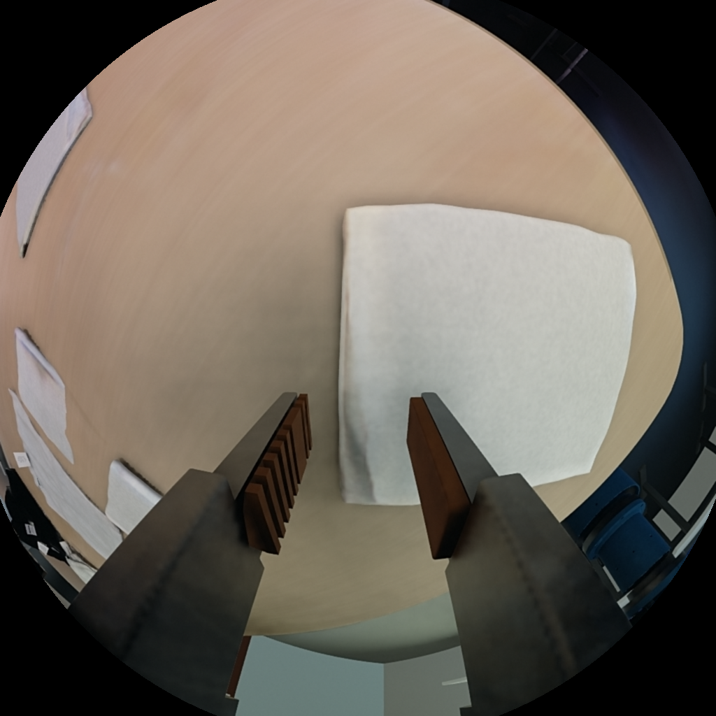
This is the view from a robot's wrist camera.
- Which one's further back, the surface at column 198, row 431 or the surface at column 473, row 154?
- the surface at column 198, row 431
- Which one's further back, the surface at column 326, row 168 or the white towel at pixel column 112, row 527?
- the white towel at pixel column 112, row 527
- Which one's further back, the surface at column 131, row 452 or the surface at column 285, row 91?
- the surface at column 131, row 452
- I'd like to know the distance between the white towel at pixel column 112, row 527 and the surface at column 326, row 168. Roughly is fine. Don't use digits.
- forty-three centimetres
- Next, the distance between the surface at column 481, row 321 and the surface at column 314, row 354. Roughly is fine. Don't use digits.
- seven centimetres
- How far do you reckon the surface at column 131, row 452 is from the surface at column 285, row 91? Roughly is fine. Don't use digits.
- twenty-five centimetres
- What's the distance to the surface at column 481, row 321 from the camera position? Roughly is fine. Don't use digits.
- ten centimetres
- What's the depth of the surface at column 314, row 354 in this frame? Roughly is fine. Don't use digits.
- twelve centimetres
